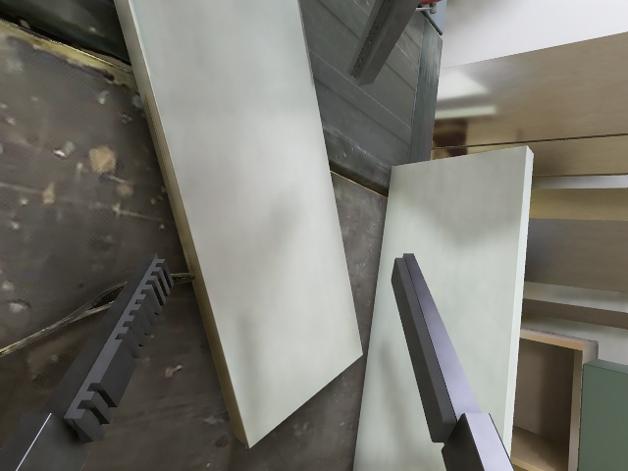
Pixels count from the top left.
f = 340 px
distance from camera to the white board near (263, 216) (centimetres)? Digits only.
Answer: 22.2
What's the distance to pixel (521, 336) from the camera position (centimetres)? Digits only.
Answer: 100.0
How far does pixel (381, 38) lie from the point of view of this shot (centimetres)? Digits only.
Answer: 17.7
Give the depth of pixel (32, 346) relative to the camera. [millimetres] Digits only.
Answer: 158
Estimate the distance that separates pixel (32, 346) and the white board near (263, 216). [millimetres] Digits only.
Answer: 135
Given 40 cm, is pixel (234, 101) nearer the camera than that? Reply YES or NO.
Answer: YES
